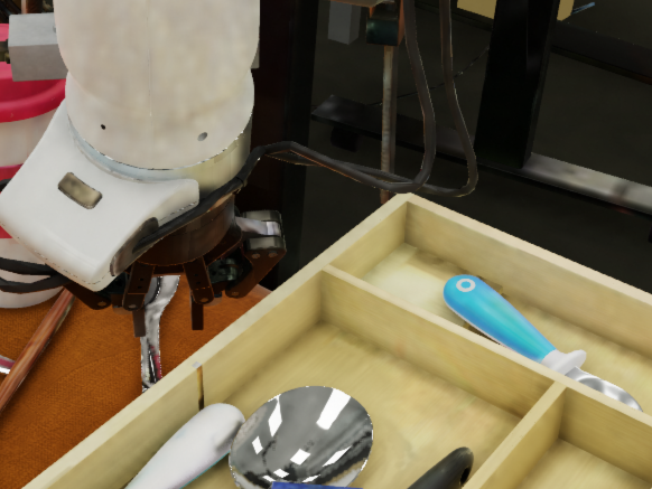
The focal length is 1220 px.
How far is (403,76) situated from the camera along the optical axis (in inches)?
85.79

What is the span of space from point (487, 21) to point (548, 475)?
1887 millimetres

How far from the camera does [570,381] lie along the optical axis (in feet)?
1.892

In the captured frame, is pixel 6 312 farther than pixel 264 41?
No

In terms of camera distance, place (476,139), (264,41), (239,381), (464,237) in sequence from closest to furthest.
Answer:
1. (239,381)
2. (464,237)
3. (264,41)
4. (476,139)

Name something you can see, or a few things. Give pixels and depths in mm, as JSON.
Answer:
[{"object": "white handled fork", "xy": [210, 443], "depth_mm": 570}]

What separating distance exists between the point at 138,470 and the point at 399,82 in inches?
64.98

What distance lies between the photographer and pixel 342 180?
1867 mm

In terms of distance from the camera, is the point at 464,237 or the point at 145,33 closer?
the point at 145,33

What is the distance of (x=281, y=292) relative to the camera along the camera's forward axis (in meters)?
0.626

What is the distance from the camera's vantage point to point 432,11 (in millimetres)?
2419

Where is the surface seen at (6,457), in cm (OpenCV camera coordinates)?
(-19.1, 12.7, 73.7)

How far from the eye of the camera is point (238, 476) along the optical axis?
556mm

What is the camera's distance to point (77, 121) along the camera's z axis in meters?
0.558

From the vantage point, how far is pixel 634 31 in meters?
2.419

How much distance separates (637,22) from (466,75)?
0.482 metres

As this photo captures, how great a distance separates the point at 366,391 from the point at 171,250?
4.87 inches

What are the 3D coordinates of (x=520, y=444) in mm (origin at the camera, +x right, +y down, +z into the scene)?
(87, 90, 546)
